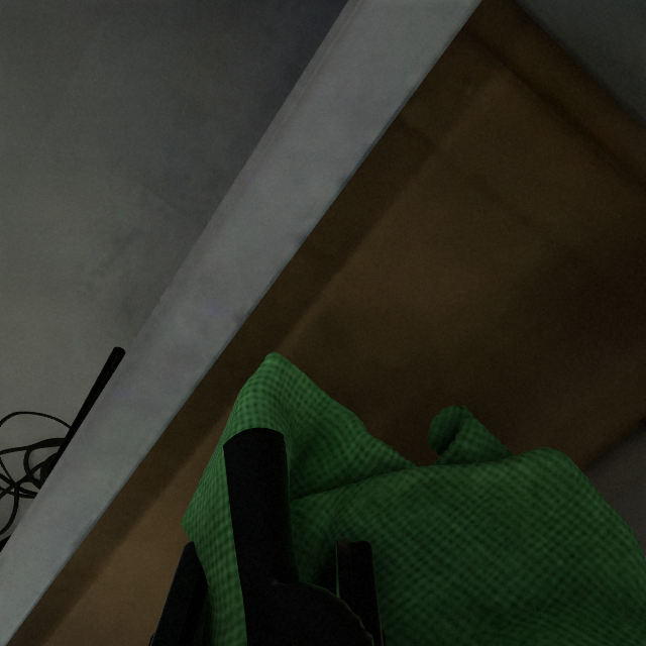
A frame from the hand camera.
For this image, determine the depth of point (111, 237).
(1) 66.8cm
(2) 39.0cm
(1) 66.8cm
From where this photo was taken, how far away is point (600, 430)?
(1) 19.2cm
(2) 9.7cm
(1) 19.2cm
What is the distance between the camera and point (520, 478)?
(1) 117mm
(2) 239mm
(1) 117mm
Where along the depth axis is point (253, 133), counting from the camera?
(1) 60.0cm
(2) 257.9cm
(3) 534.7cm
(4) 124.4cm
(1) 60.0cm
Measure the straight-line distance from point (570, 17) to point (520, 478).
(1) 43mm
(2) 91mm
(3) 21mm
(2) 91mm
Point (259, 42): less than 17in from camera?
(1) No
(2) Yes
(1) No
